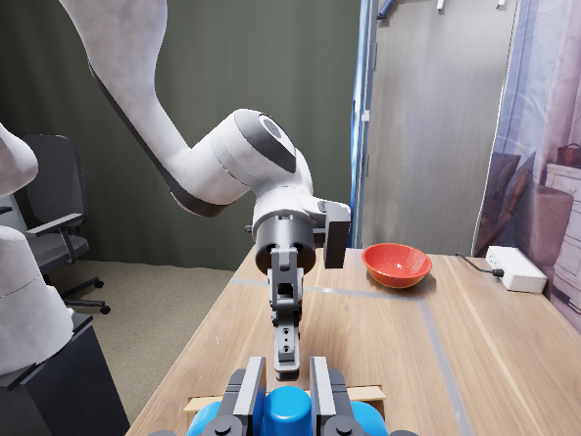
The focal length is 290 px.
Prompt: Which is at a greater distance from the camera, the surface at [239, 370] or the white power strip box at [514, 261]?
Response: The white power strip box at [514, 261]

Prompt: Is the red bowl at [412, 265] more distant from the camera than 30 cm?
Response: Yep

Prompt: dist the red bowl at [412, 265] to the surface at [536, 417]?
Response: 38.1 cm

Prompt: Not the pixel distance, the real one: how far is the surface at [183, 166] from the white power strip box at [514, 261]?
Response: 77.4 cm

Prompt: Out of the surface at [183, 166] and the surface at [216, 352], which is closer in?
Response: The surface at [183, 166]

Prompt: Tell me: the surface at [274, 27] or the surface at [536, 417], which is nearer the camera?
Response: The surface at [536, 417]

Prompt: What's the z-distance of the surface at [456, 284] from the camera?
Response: 69.9 cm

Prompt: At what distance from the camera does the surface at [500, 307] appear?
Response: 62.0 cm

